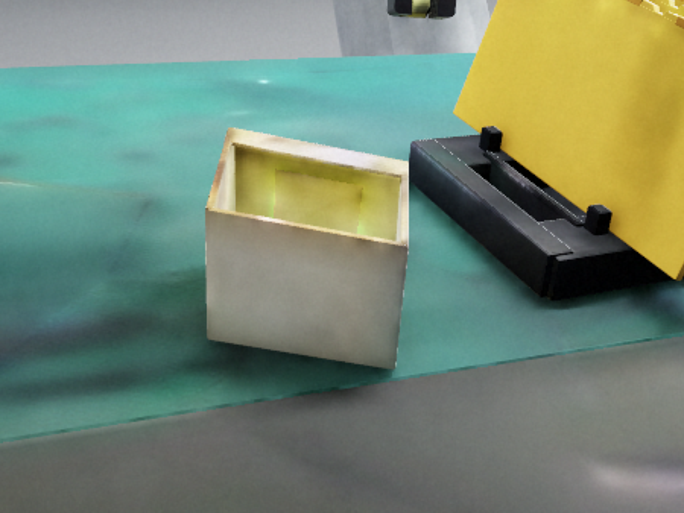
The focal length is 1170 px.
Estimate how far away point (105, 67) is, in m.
0.785
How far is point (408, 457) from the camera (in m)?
0.453
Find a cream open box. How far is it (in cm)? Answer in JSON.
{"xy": [288, 234], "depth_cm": 47.3}
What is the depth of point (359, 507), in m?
0.424
